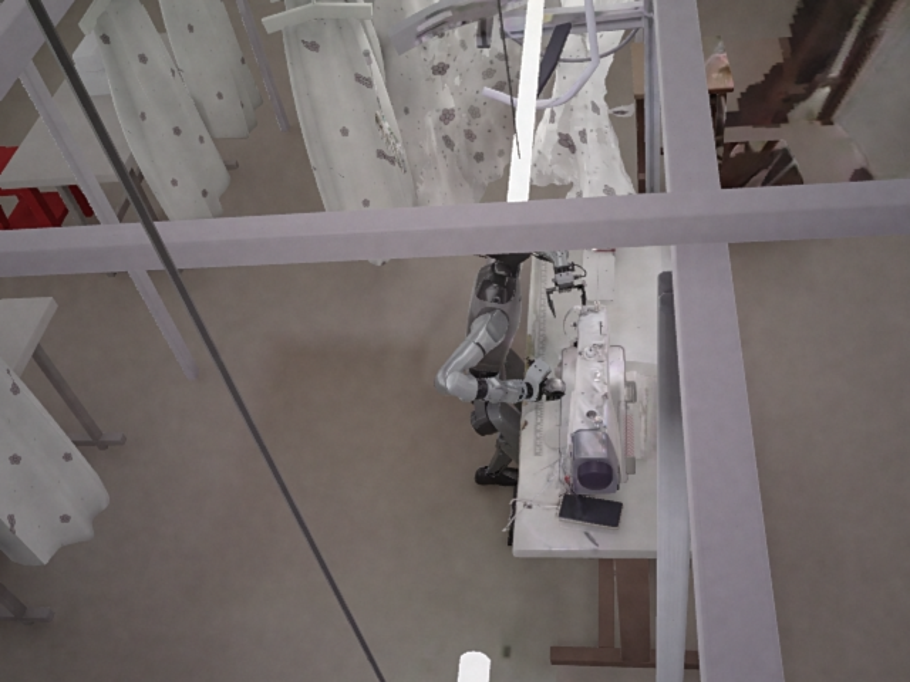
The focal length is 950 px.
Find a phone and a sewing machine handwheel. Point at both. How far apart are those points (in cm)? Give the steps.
Phone: pixel (607, 517), depth ≈ 239.5 cm
Sewing machine handwheel: pixel (589, 478), depth ≈ 228.1 cm
Gap across the image ≈ 13.2 cm
Depth gap = 239.5 − 228.1 = 11.4 cm
Distance = √(gap across the image² + depth gap²) = √(13.2² + 11.4²) = 17.4 cm
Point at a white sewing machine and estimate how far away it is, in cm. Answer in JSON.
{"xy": [586, 395], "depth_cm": 240.7}
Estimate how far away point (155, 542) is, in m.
3.546
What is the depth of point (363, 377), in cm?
394.2
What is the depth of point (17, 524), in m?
2.850
